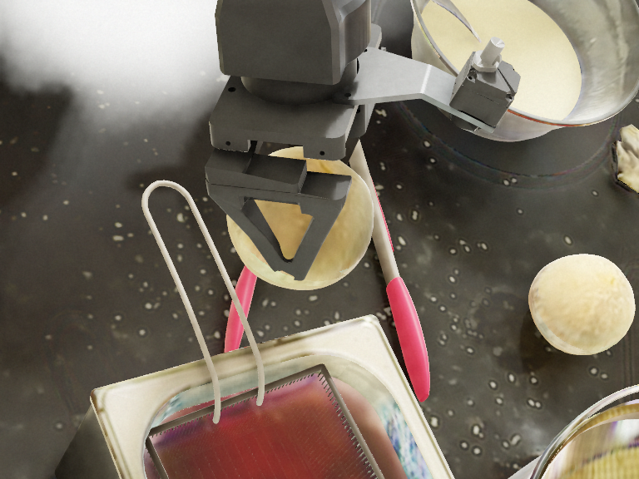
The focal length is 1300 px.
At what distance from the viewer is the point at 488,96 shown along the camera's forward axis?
1.990 feet

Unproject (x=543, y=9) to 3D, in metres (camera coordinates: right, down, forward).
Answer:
(0.187, -0.192, 1.085)

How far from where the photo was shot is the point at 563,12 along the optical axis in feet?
3.54

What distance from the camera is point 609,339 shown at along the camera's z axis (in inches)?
36.41

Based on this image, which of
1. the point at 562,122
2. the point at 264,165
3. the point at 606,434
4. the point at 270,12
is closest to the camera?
the point at 270,12

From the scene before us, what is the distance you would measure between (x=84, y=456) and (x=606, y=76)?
1.777ft

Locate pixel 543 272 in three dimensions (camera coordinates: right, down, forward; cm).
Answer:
(16.2, 2.4, 94.1)

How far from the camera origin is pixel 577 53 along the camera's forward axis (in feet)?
3.52

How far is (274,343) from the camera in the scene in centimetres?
73.2

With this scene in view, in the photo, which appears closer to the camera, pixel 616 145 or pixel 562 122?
pixel 562 122

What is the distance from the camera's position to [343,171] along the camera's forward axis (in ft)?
2.25

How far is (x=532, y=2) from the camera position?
1.09 meters

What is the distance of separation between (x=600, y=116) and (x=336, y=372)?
334 mm

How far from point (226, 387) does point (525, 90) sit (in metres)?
0.43

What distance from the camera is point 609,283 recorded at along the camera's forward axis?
92.0 cm

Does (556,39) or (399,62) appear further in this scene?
(556,39)

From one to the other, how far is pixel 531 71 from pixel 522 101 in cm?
3.5
